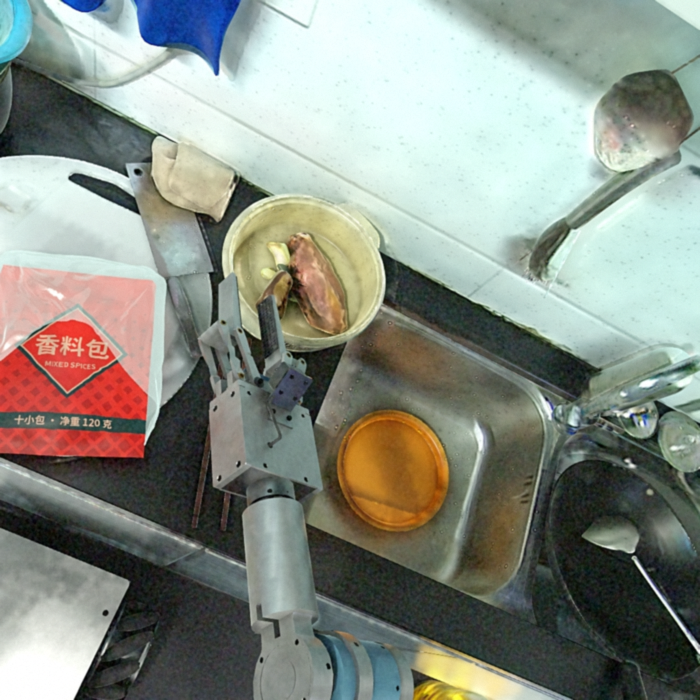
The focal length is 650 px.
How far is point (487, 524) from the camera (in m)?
1.01
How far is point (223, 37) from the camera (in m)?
0.65
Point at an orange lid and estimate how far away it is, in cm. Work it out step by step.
Position in the image: (400, 470)
Edge pixels: (365, 415), (420, 526)
Size in pixels = sqrt((420 - 365)^2 + (526 - 415)^2) = 124 px
Actual size ≈ 19.8 cm
Distance from the camera = focal length * actual size / size in pixels = 650 * 19.8 / 124 = 103.8 cm
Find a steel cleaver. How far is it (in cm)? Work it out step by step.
Position in the image: (180, 227)
Edge pixels: (155, 262), (205, 245)
Size in pixels = sqrt((205 - 155)^2 + (262 - 245)^2) = 53 px
Actual size ≈ 7.0 cm
Distance from the camera = focal length * actual size / size in pixels = 650 * 7.0 / 53 = 85.8 cm
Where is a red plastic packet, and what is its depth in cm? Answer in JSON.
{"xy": [81, 292], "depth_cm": 71.7}
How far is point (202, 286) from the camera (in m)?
0.84
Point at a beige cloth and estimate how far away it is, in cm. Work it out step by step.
Position in the image: (210, 188)
Edge pixels: (152, 161), (231, 196)
Size in pixels = sqrt((231 - 152)^2 + (196 - 161)^2) = 86 px
Actual size ≈ 11.1 cm
Distance from the camera = focal length * actual size / size in pixels = 650 * 11.1 / 86 = 83.9 cm
